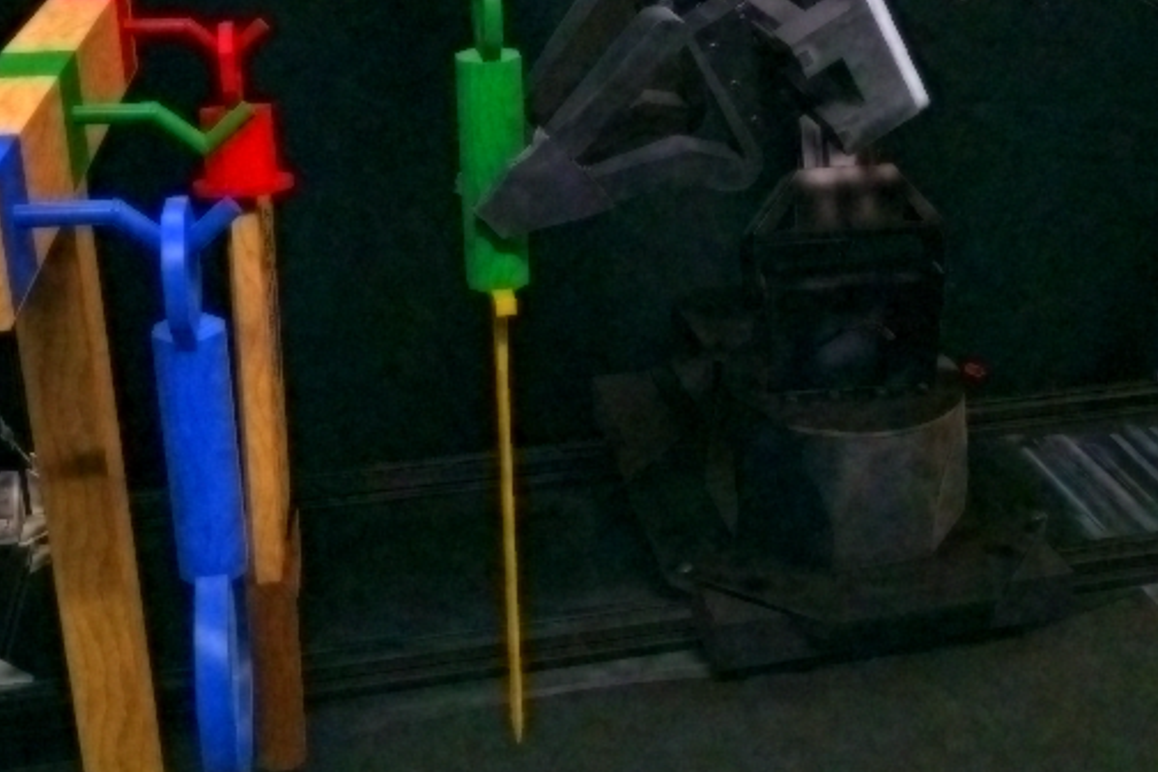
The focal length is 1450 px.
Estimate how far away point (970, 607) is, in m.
0.69
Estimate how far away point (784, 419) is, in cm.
69.7
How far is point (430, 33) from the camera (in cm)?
78.6
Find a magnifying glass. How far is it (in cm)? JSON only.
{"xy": [196, 371], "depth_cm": 33.7}
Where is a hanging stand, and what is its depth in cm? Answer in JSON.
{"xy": [72, 88], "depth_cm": 40.1}
